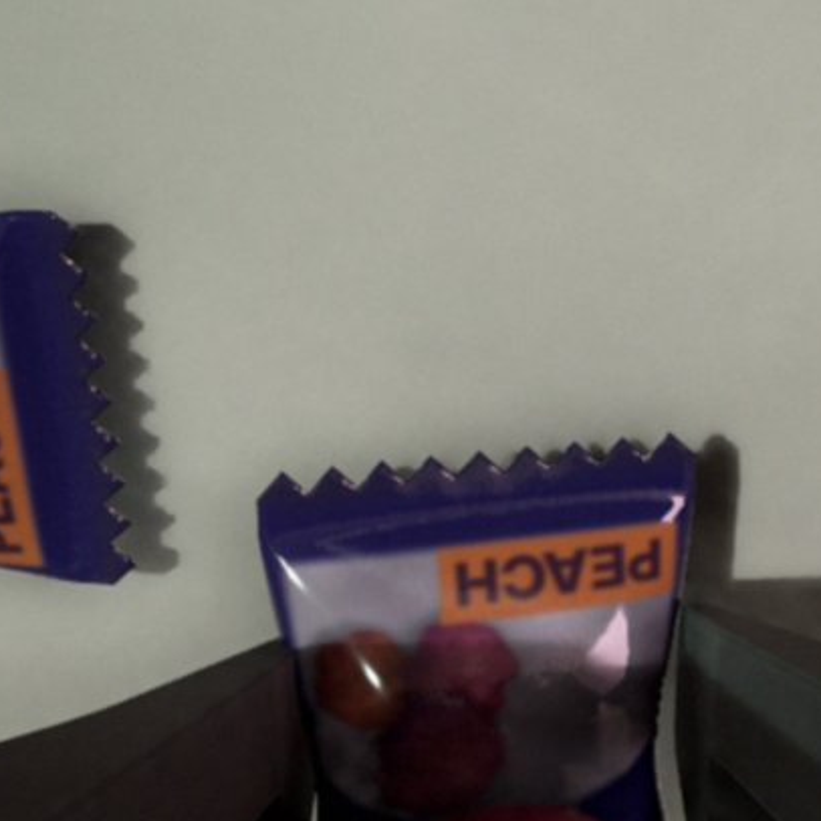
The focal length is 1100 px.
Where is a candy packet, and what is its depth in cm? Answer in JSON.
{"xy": [464, 604], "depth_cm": 8.7}
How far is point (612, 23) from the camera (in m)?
0.101
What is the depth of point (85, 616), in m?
0.113
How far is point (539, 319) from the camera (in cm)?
10.7
